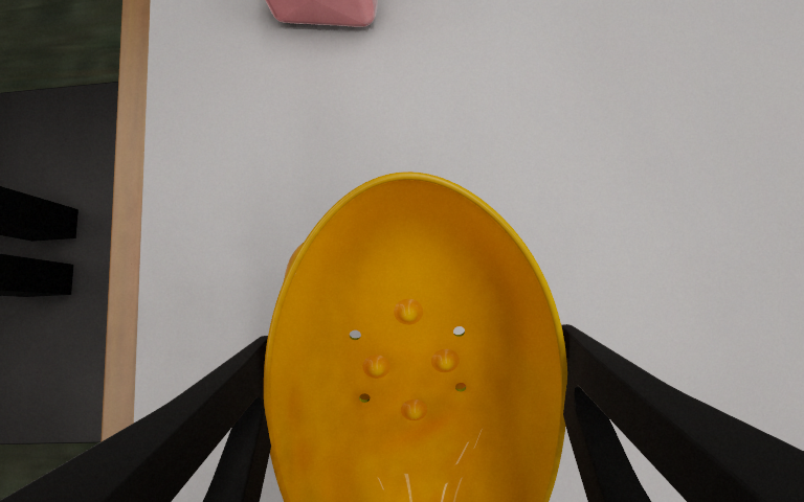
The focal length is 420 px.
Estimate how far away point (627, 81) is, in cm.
28.5
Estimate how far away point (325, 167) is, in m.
0.29
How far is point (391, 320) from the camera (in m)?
0.13
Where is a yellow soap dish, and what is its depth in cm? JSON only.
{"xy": [341, 390], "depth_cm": 13.7}
